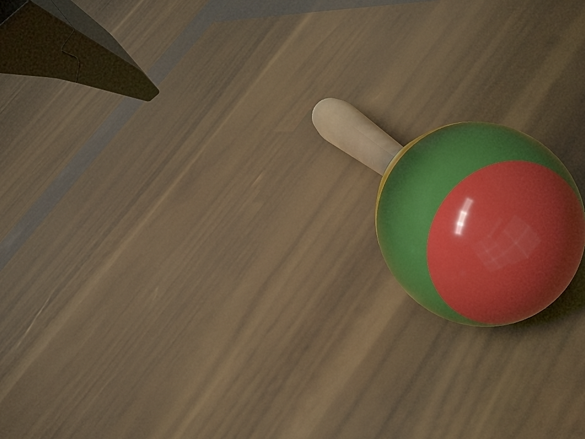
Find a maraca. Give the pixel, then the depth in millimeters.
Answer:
(477, 247), 363 millimeters

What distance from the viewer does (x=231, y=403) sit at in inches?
18.00

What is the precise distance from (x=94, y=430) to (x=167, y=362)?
3.5cm

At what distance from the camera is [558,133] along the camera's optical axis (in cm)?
45.6

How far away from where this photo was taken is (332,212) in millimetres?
504

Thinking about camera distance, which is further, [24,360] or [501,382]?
[24,360]

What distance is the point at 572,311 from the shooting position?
39.2 cm

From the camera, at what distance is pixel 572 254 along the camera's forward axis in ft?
1.220

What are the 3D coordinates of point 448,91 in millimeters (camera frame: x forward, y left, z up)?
(516, -58, 48)

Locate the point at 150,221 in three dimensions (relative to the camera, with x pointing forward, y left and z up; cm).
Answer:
(58.3, 6.0, -0.1)

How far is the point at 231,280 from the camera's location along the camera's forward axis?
1.678 feet

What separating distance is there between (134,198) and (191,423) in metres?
0.168

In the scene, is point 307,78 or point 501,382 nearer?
point 501,382

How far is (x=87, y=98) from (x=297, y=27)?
14.5cm

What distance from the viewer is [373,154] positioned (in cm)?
46.9

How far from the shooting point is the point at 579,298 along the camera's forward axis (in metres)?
0.394

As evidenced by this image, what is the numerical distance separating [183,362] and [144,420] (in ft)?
0.083
